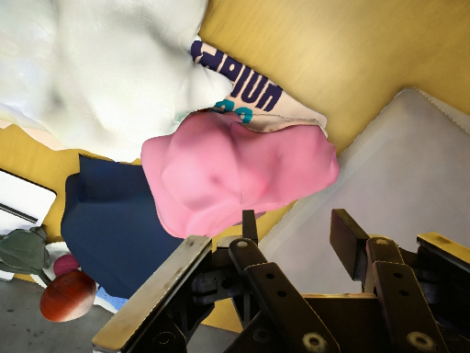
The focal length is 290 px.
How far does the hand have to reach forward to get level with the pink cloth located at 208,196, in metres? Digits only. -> 0.147
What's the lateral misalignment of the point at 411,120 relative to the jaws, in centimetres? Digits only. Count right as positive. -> +15.1
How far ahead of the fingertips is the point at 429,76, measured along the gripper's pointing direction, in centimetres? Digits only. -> 19.4
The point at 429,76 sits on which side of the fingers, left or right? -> right
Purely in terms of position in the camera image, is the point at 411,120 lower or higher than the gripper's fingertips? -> Higher.
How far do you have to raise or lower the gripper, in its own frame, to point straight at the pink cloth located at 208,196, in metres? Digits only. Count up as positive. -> -0.037
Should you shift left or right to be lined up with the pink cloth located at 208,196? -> left
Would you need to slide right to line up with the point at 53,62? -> No.
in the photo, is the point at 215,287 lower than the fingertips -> Yes.
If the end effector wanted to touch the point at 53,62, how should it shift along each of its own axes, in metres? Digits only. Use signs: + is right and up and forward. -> [-0.199, +0.100, +0.125]
